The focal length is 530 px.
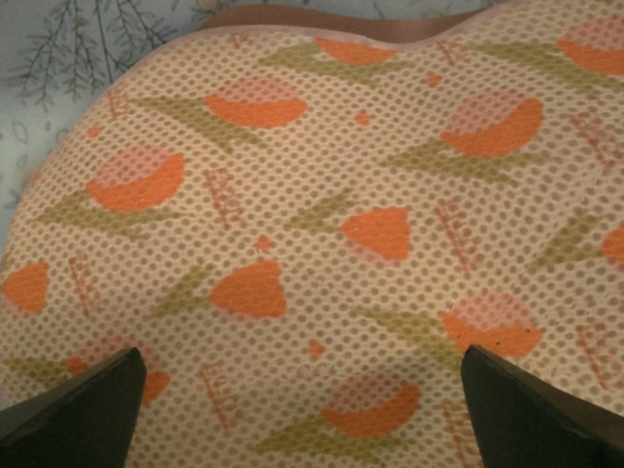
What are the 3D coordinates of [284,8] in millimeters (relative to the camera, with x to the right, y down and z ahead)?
(-12, -94, 219)

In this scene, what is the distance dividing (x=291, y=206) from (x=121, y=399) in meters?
0.077

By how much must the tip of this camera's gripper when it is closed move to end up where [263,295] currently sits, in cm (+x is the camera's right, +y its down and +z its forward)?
(-1.3, -0.9, 2.7)

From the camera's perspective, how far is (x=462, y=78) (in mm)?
184

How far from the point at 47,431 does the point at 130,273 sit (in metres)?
0.086

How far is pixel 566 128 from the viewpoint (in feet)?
0.563

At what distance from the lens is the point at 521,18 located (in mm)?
188

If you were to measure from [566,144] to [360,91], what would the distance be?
0.069m

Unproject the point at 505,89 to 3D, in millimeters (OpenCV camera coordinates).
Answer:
(65, -48, 179)

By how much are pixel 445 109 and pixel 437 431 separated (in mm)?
106

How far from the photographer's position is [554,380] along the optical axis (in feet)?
0.540

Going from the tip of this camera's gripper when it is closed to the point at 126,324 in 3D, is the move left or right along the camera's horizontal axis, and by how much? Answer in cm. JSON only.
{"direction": "left", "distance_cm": 5.9}

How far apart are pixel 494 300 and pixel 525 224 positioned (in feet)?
0.083

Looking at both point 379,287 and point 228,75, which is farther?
point 228,75

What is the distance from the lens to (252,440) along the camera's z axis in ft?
0.556

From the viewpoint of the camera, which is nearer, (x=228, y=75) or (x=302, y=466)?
(x=302, y=466)

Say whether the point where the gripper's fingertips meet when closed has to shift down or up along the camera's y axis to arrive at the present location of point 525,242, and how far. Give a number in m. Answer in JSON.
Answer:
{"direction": "up", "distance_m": 0.026}

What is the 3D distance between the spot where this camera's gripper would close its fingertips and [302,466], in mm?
55

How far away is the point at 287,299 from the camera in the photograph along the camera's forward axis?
0.549 feet

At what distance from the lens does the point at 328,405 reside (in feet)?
0.554

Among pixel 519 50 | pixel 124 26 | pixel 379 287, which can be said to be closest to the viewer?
pixel 379 287

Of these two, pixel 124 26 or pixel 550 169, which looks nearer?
pixel 550 169

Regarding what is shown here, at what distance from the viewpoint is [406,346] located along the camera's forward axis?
165 millimetres

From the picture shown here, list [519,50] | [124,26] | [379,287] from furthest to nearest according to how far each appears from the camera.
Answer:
[124,26]
[519,50]
[379,287]

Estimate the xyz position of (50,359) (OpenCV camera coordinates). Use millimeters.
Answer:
(-90, 43, 179)

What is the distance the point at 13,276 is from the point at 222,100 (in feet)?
0.322

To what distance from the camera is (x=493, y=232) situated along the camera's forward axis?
167mm
